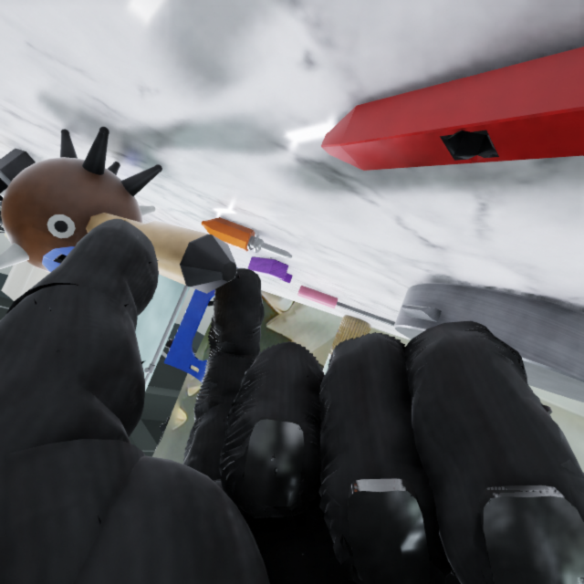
1. Report the depth value at the purple l-shaped block at pixel [268, 269].
[A] 19.1 centimeters
[B] 31.7 centimeters
[C] 52.6 centimeters
[B] 31.7 centimeters
2. whats closer to the camera the pink-handled metal rod at pixel [310, 294] or the brown spiky toy at pixel [76, 206]
[A] the brown spiky toy
[B] the pink-handled metal rod
[A] the brown spiky toy
3. Distance of the purple l-shaped block at pixel [268, 269] relative to pixel [26, 343]?
[A] 9.5 centimeters
[B] 13.5 centimeters
[C] 19.2 centimeters
[D] 27.2 centimeters
[D] 27.2 centimeters
4. does the blue curved panel at pixel [185, 333] sit further than 30 centimeters away from the lens
[A] No
[B] Yes
[B] Yes
5. Tell me which of pixel [538, 196] and the red spike at pixel [433, 122] is more distant from the lens.
[A] the red spike at pixel [433, 122]
[B] pixel [538, 196]
[B] pixel [538, 196]
6. Distance from the brown spiky toy at pixel [76, 206] to the pink-handled metal rod at pixel [310, 294]?
[A] 20.5 centimeters
[B] 30.3 centimeters
[B] 30.3 centimeters
